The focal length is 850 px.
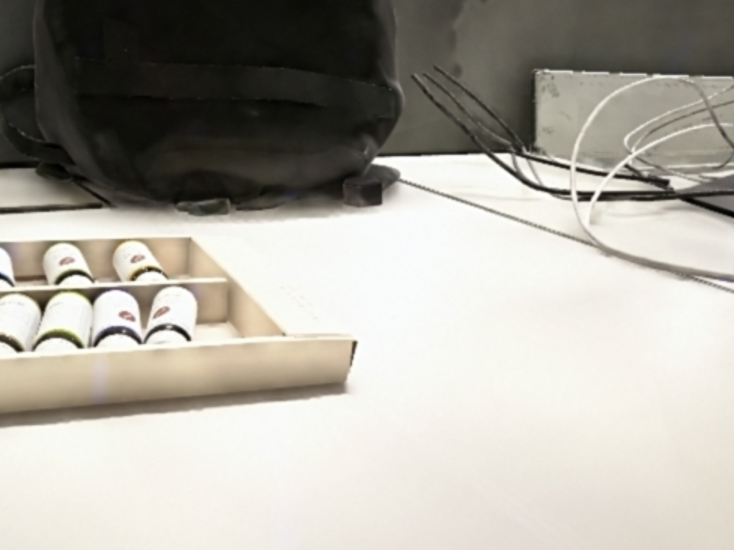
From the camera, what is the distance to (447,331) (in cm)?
50.3

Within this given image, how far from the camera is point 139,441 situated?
341 millimetres

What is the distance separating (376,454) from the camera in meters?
0.353

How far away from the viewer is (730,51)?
1472 millimetres

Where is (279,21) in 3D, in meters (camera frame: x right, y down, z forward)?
(-0.080, -0.226, 0.764)

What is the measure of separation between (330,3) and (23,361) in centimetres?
54.5

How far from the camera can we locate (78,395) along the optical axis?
358 mm

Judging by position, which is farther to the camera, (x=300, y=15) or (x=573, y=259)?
(x=300, y=15)

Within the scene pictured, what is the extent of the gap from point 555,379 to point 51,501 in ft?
0.863

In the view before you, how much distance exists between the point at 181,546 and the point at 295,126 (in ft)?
1.773

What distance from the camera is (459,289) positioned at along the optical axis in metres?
0.583

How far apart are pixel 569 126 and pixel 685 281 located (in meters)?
0.626

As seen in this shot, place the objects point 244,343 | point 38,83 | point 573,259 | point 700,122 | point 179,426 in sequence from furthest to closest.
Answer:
point 700,122
point 38,83
point 573,259
point 244,343
point 179,426

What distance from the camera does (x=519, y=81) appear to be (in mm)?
1206

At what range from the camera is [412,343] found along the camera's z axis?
0.478m

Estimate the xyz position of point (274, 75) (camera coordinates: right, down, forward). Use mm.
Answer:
(-83, -176, 756)

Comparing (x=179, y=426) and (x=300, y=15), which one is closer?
(x=179, y=426)

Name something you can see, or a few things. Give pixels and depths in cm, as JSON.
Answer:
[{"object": "white bottle", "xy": [17, 320], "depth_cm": 38.2}, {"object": "black backpack", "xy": [257, 45], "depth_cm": 75.3}]
